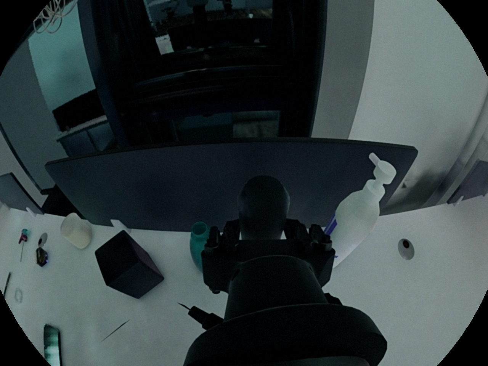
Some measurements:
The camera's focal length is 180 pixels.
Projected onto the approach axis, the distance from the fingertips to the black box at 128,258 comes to 83 millimeters.
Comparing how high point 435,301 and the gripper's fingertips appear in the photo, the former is lower.
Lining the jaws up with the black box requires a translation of 288 millimeters to the left and 134 millimeters down.
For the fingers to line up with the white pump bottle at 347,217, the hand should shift 126 millimeters to the right.
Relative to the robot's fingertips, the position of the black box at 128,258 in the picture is lower.
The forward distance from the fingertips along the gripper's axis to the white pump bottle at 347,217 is 7 millimeters.
